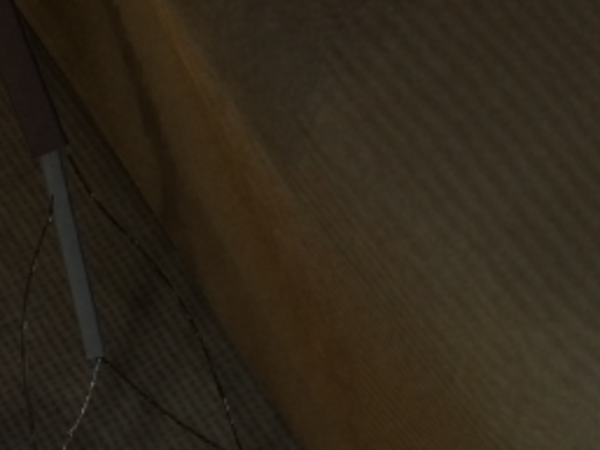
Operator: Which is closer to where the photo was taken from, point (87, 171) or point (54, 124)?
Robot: In this photo, of point (87, 171) and point (54, 124), the one closer to the camera is point (54, 124).
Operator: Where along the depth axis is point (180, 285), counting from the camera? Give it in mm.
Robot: The camera depth at point (180, 285) is 1109 millimeters.
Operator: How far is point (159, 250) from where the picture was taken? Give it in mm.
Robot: Point (159, 250) lies at roughly 1122 millimeters from the camera.
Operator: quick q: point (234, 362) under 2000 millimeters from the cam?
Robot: yes
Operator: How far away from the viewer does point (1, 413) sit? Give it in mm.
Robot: Point (1, 413) is at a depth of 1084 millimeters.
